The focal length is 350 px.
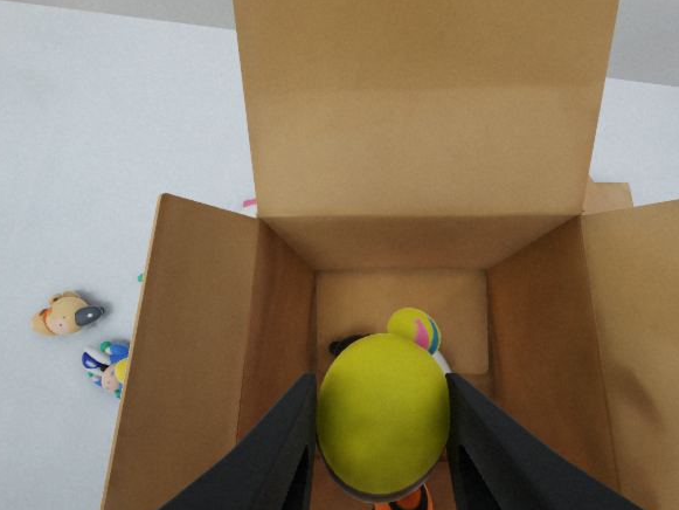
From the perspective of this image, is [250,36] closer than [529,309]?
Yes

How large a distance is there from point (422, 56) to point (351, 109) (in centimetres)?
3.6

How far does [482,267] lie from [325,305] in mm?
139

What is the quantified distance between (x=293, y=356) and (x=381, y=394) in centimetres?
18.5

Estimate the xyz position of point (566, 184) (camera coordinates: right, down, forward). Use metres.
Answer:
(0.103, -0.032, 0.150)

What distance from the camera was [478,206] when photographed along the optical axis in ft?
0.520

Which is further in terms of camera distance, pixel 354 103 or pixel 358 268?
pixel 358 268

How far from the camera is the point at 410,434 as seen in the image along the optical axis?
0.071 m

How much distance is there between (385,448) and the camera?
0.071m

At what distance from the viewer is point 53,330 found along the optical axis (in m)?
0.326

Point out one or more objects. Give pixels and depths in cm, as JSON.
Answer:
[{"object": "tan animal figurine", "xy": [78, 316], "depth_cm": 32.9}]

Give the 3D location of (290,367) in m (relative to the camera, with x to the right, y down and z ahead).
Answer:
(-0.032, 0.075, 0.240)

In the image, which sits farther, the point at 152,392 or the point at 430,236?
the point at 430,236

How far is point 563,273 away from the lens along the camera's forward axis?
17.1cm

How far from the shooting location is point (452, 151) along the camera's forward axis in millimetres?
151

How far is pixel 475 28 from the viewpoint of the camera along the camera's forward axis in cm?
13.3

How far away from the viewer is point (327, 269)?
31.7cm

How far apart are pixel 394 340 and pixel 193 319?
0.280 ft
